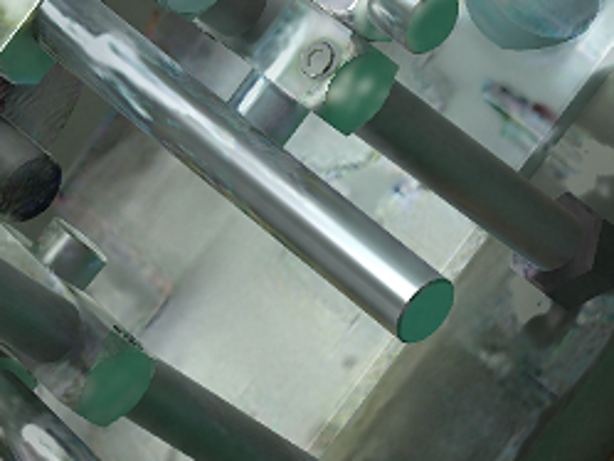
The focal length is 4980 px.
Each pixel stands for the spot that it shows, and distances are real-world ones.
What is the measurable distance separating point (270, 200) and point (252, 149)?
0.81 inches

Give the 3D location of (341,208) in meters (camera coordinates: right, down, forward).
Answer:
(0.011, -0.007, 1.588)

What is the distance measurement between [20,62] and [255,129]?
0.099m

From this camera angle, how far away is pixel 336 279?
5.188ft

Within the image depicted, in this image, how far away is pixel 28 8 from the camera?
1.660 metres

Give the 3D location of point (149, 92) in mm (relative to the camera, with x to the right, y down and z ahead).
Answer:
(-52, -45, 1630)

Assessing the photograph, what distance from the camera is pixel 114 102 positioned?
5.387 feet

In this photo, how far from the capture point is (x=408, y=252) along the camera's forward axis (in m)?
1.575

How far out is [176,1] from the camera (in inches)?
64.61

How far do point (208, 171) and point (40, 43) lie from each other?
3.43 inches

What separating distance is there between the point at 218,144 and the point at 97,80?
0.186 feet

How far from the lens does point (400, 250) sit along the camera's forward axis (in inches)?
62.01

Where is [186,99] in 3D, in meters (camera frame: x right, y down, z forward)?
(-0.039, -0.043, 1.624)

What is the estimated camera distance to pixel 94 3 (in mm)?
1658

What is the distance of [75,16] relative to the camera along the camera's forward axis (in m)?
1.653

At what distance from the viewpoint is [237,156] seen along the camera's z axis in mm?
1607

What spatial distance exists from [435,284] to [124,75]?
14.0 cm

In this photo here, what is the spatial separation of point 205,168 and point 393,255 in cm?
7.8
